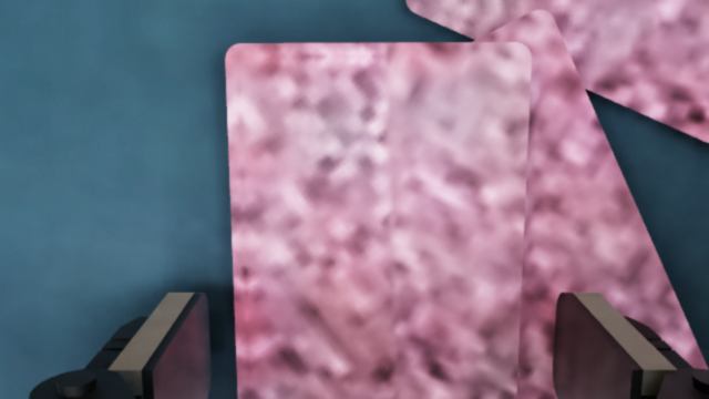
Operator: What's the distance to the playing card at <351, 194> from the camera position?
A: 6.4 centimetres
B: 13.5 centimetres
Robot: B
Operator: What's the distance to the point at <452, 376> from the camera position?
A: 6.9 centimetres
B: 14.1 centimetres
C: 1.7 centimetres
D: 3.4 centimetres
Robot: B
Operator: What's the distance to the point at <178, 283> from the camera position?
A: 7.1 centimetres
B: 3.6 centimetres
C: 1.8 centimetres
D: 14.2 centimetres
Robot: D
